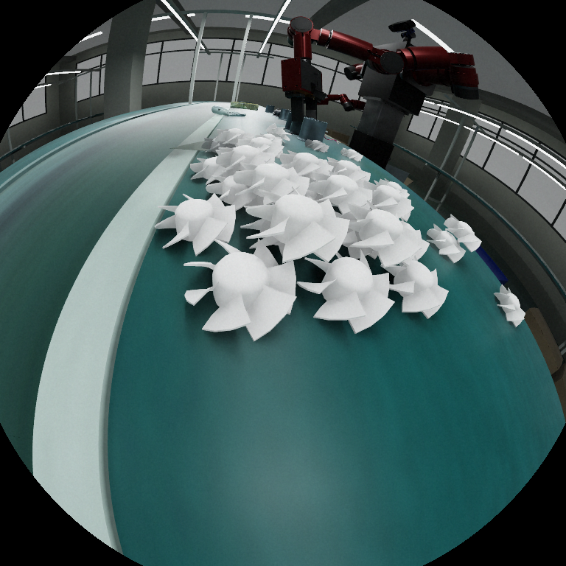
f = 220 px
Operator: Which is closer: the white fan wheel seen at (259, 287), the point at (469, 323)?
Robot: The white fan wheel seen at (259, 287).
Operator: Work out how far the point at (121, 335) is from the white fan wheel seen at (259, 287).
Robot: Around 5.7 centimetres.
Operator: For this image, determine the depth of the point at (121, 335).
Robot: Around 6.4 centimetres.
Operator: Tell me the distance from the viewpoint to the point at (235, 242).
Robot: Around 11.2 centimetres.
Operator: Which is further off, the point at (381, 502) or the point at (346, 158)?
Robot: The point at (346, 158).
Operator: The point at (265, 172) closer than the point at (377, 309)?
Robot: No.
